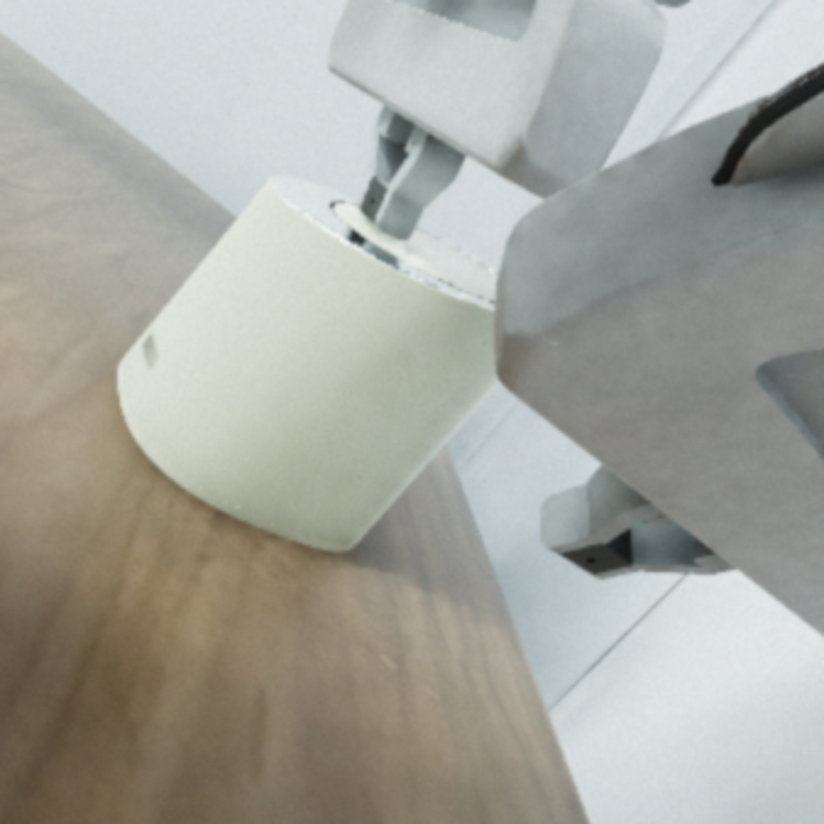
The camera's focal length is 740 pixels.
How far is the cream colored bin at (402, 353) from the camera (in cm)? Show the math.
Real span: about 13.4 cm
Opposite edges: (200, 265), (432, 455)
Apparent span = sqrt((432 - 200)^2 + (455 - 265)^2) = 300 px
Depth = focal length * real span / apparent span = 740 * 13.4 / 300 = 33.1 cm
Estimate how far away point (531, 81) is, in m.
0.238
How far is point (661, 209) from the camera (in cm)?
11.9
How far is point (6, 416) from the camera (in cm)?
26.6
